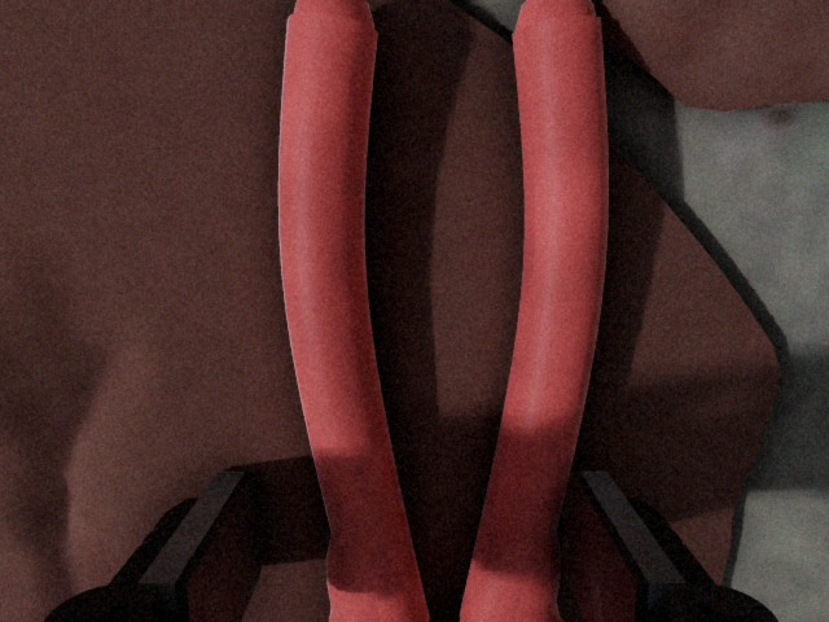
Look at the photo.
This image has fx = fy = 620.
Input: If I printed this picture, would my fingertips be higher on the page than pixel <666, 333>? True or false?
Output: false
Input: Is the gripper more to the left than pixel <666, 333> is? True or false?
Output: true
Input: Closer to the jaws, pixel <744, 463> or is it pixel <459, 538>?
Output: pixel <459, 538>
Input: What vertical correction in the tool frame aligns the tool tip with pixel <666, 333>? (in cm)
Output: up by 3.5 cm
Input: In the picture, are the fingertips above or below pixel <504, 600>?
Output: above
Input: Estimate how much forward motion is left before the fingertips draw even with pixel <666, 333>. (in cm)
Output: 0.8 cm
